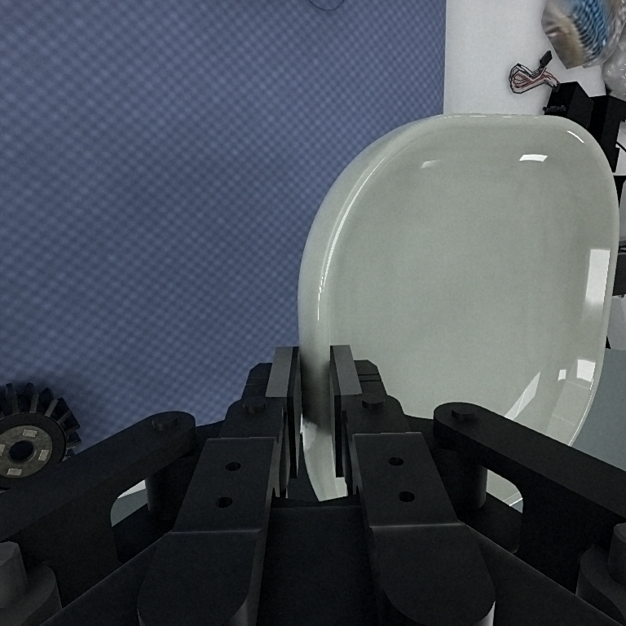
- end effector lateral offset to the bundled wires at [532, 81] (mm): right by 201
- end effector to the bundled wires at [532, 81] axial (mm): 372
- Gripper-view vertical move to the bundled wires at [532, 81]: up
